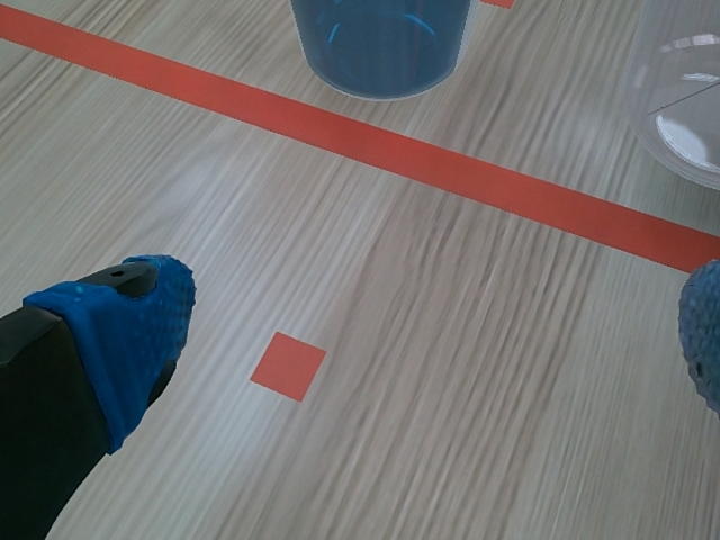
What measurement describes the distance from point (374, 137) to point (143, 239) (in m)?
0.103

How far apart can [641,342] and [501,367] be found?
5.0 cm

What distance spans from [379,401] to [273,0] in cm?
21.4

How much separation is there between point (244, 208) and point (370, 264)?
0.057 m

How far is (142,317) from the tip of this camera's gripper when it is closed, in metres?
0.055

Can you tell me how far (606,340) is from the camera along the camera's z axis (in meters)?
0.212

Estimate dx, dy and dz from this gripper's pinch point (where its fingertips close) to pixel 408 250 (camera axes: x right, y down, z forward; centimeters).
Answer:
(0.4, -0.7, 11.1)

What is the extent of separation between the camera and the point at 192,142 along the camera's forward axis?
10.38 inches

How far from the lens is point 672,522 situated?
18.2 cm

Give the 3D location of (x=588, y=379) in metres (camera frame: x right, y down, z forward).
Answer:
(0.076, 0.037, 0.205)

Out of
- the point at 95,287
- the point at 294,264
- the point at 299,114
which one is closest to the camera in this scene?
the point at 95,287

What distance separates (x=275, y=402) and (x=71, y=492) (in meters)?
0.109

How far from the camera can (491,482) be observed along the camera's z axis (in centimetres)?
18.9

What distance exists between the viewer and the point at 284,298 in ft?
0.735

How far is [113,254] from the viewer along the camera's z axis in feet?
0.775

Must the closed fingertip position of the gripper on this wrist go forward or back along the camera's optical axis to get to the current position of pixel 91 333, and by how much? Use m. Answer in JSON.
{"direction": "back", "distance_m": 0.030}

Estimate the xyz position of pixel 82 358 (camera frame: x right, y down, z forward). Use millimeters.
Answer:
(-41, 13, 91)

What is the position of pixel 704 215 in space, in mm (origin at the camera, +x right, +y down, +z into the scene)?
(132, -21, 236)

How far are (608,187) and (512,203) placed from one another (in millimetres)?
39

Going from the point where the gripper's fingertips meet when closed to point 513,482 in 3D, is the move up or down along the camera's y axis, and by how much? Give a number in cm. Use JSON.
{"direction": "down", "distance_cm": 6.6}

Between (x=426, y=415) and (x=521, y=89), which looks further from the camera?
(x=521, y=89)

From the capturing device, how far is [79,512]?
0.620ft

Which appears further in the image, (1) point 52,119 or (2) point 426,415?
(1) point 52,119

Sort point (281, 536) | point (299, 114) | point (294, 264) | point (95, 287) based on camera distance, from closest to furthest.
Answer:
point (95, 287)
point (281, 536)
point (294, 264)
point (299, 114)

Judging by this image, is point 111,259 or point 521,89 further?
point 521,89

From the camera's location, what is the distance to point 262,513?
0.187 metres

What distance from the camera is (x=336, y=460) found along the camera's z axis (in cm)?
19.4
